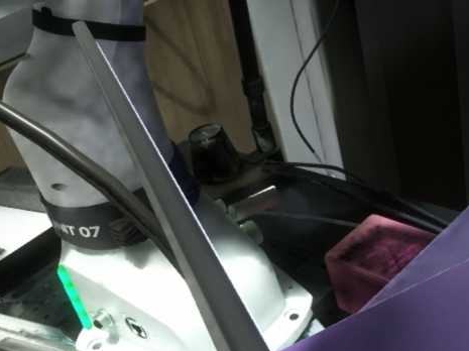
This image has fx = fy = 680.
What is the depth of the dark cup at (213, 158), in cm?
92.1
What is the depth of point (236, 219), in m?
0.617
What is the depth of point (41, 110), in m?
0.474
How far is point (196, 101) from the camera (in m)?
1.321
